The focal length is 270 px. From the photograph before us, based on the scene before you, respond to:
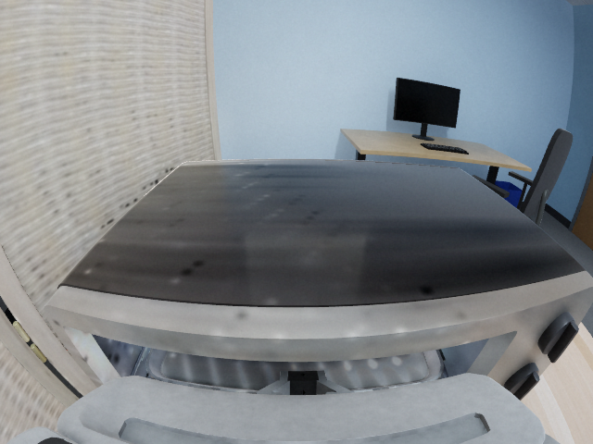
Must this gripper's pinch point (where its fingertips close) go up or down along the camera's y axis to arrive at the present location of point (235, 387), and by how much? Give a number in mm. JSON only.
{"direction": "down", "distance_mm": 25}

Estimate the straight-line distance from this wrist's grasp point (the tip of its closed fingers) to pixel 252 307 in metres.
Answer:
0.079

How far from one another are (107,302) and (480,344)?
0.250 metres

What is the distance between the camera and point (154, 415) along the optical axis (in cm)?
7.7

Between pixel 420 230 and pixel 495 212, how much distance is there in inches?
4.31

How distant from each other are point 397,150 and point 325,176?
1.441 meters

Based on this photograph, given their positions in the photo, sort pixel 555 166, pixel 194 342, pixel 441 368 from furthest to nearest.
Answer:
pixel 555 166, pixel 441 368, pixel 194 342

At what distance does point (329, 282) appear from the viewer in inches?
5.29

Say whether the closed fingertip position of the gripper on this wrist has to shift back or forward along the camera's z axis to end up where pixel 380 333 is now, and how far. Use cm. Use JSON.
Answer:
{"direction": "back", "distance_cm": 5.1}

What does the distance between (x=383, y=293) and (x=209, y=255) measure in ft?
0.331

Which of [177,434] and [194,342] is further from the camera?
[194,342]

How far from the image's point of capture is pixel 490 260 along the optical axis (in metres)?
0.146

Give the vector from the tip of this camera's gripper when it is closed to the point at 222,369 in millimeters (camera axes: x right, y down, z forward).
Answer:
(-65, 17, 35)

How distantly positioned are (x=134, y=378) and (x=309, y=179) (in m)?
0.226

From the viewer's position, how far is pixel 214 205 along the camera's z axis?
21.2 cm

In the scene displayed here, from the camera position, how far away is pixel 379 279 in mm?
136

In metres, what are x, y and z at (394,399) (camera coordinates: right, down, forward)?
(0.045, 0.081, 0.097)

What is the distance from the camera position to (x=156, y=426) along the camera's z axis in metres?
0.072

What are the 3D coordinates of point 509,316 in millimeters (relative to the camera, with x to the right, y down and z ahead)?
(118, 52, 107)

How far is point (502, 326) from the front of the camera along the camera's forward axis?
0.111 m

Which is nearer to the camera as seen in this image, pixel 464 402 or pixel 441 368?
pixel 464 402

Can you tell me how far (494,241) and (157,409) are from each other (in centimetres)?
23.6

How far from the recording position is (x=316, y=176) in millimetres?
275

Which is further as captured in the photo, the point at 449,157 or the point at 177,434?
the point at 449,157

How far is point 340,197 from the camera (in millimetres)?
228

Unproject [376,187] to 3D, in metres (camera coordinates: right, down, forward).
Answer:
(0.079, -0.034, 0.251)

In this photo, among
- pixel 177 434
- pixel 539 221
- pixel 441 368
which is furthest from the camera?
pixel 539 221
